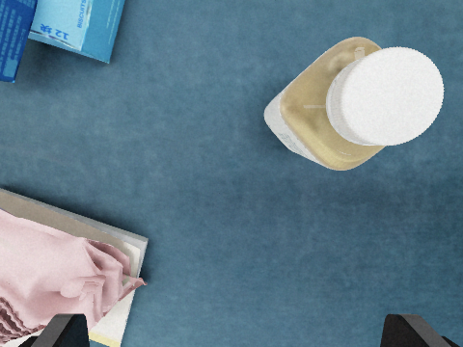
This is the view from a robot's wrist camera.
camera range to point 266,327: 12.4 inches
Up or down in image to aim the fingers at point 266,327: down
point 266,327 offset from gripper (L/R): right by 2.2 inches
